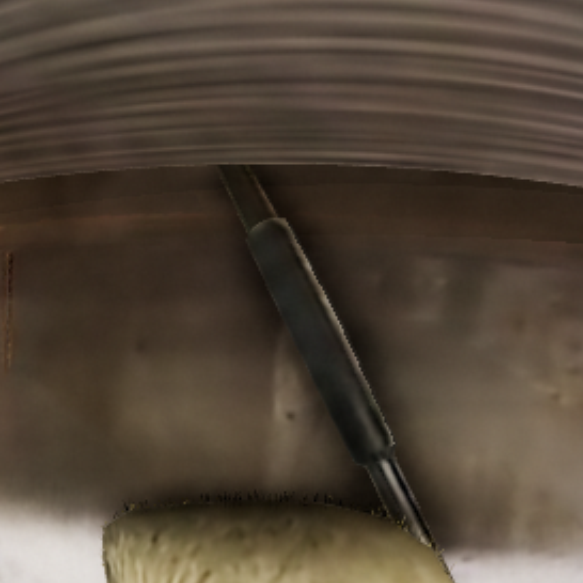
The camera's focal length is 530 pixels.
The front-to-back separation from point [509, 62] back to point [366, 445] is 0.056 m.
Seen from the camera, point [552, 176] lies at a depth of 0.093 m.
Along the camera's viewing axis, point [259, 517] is 0.126 m out.
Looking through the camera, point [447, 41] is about 0.068 m away.
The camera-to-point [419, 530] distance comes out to 0.119 m.
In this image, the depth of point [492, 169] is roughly 0.095 m.
